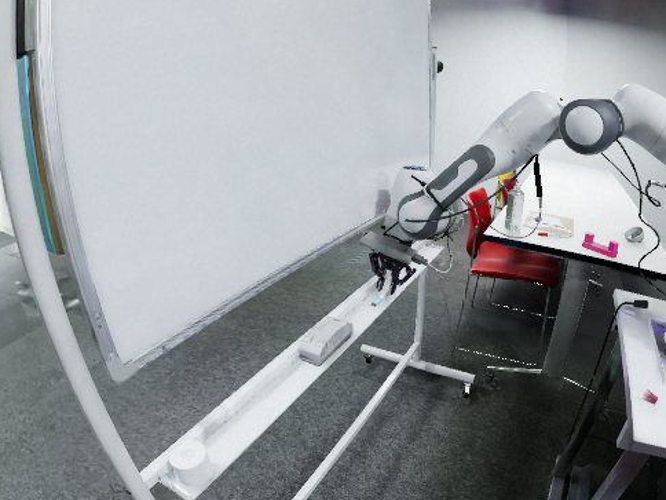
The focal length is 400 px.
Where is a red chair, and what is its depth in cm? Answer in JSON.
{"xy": [540, 267], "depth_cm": 184.9}
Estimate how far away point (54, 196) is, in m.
0.336
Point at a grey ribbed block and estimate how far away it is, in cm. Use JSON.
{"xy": [333, 335], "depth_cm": 85.6}
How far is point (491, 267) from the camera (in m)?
1.955
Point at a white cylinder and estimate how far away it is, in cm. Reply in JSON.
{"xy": [185, 453], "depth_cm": 55.8}
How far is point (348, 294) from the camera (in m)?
2.597
